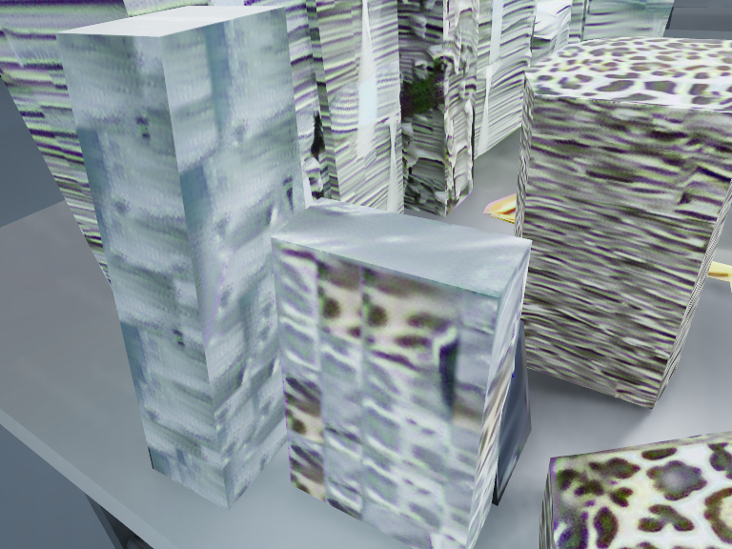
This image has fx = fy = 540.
Of the pale grey rectangular block @ <368, 425> and point <164, 152>, which sits deeper in the scene? Answer in JSON.
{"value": "pale grey rectangular block @ <368, 425>"}
How far is it from point <164, 152> over to point <671, 246> (m)? Answer in JSON.
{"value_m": 0.304}
What's the depth of point <342, 395> in this frame (m)? Answer in JSON.
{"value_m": 0.317}
